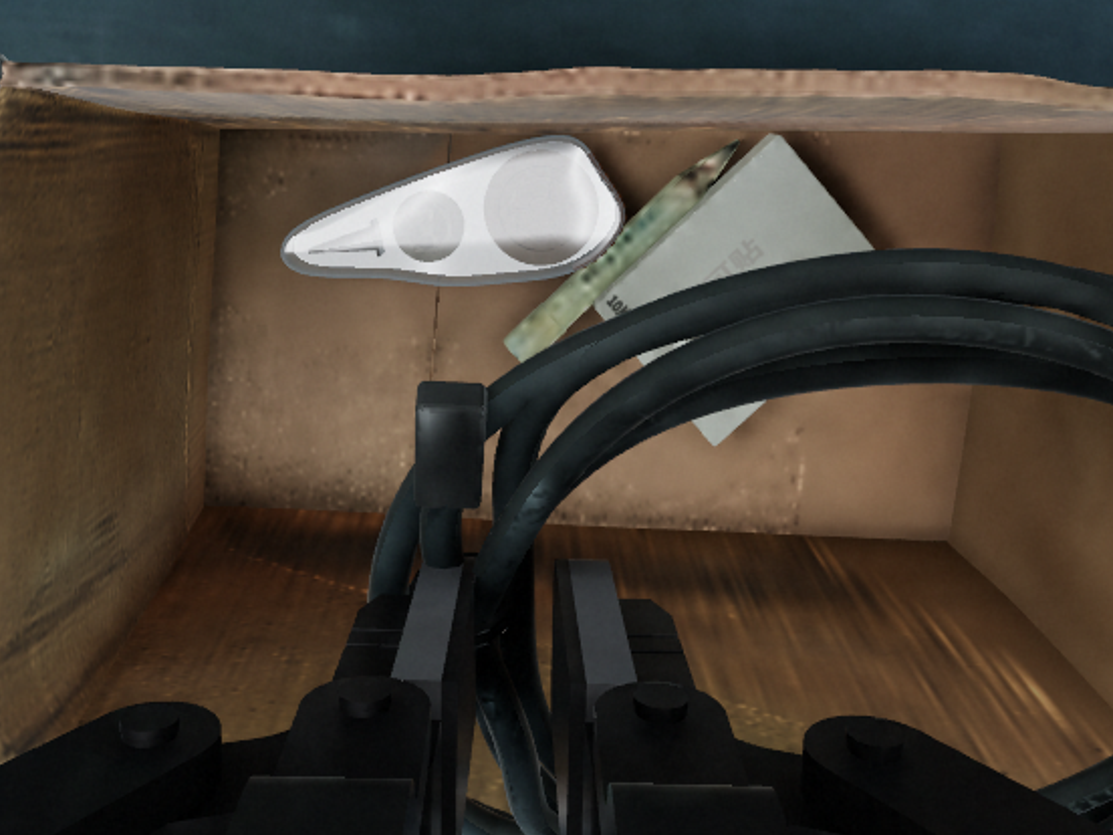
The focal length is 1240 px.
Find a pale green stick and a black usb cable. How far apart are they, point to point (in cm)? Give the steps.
Pale green stick: pixel (611, 267), depth ≈ 34.8 cm
Black usb cable: pixel (807, 321), depth ≈ 12.9 cm
Offset in the image plane ≈ 0.9 cm
Depth offset = 34.8 - 12.9 = 21.9 cm
Straight-line distance = √(offset in the image plane² + depth offset²) = √(0.9² + 21.9²) = 21.9 cm
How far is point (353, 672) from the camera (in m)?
0.131
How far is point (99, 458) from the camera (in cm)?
27.2
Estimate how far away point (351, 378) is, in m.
0.362
